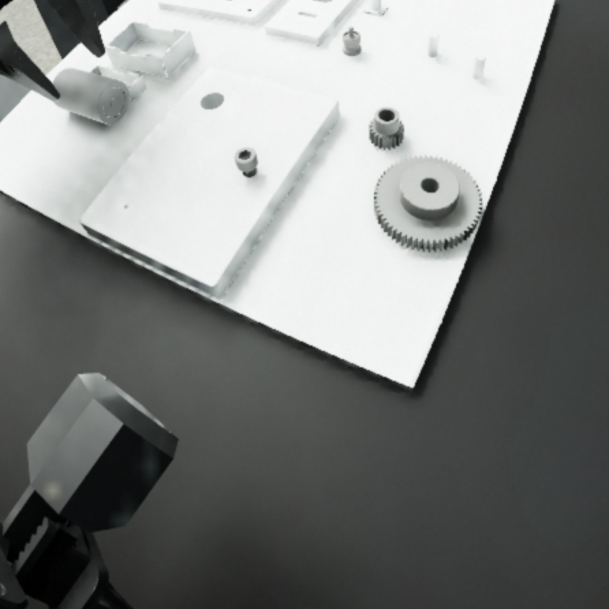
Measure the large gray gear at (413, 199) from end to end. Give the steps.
Physical size ≈ 6.2 cm
Edge pixels: (374, 190), (480, 216)
Apparent size = sqrt((480 - 374)^2 + (216 - 190)^2) = 109 px
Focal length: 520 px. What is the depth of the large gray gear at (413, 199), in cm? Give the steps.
Distance from the camera = focal length * physical size / apparent size = 520 * 6.2 / 109 = 29.6 cm
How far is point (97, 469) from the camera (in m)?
0.123
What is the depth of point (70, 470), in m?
0.122
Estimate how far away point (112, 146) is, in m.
0.344
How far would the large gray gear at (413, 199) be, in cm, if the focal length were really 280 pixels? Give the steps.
Distance from the camera = focal length * physical size / apparent size = 280 * 6.2 / 109 = 15.9 cm
